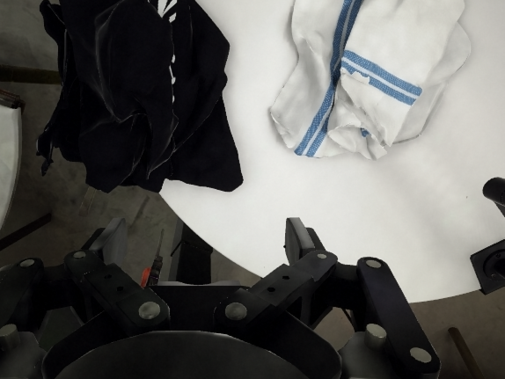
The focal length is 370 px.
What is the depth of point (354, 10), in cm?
47.5
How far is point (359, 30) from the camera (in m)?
0.444
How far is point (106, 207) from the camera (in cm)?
130.4
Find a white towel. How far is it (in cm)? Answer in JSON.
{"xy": [364, 105], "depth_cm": 47.0}
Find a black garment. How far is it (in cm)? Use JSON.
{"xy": [164, 117], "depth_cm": 42.5}
